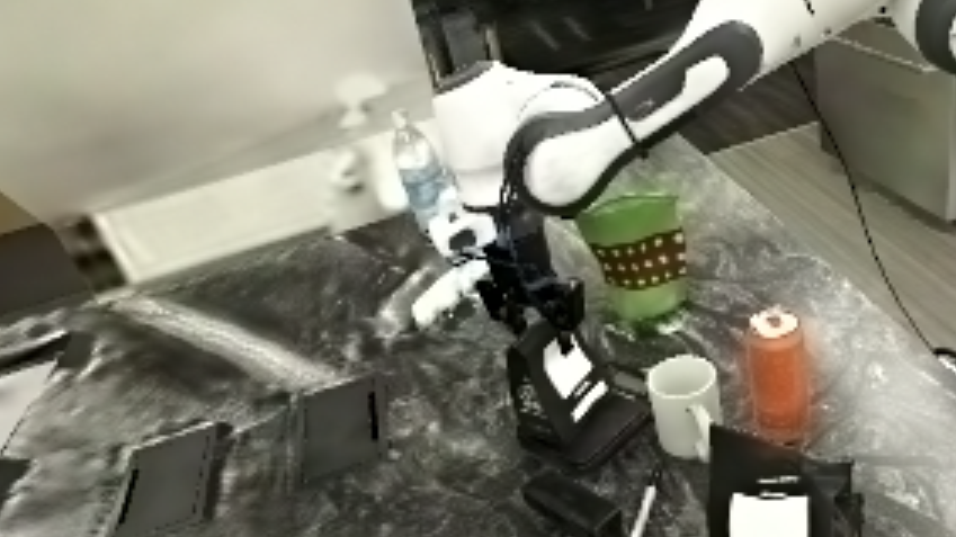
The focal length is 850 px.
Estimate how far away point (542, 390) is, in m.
1.028
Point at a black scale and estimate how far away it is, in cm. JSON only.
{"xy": [633, 403], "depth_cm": 109.2}
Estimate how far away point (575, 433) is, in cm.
106.7
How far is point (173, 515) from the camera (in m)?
1.145
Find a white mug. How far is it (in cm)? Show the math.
Position in the image: (687, 379)
Edges: (679, 358), (692, 459)
Span in the image = sqrt((692 - 679)**2 + (459 - 358)**2) = 102 px
True span ~ 12.3 cm
Depth = focal length * true span / span in the image = 850 * 12.3 / 102 = 102.5 cm
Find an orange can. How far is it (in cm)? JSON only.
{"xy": [765, 342], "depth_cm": 93.8}
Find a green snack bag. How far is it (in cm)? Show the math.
Position in the image: (650, 251)
Edges: (624, 195), (644, 316)
Span in the image = sqrt((644 - 624)**2 + (316 - 195)**2) = 123 px
True span ~ 19.0 cm
Depth = focal length * true span / span in the image = 850 * 19.0 / 123 = 131.3 cm
